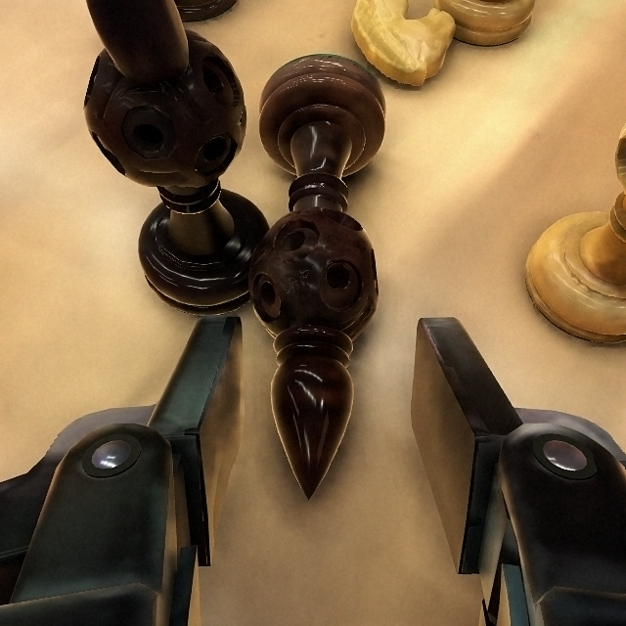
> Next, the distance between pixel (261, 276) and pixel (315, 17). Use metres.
0.107
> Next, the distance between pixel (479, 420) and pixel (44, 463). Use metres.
0.051
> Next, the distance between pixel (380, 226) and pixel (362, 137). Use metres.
0.022
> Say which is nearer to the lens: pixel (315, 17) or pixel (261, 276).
pixel (261, 276)
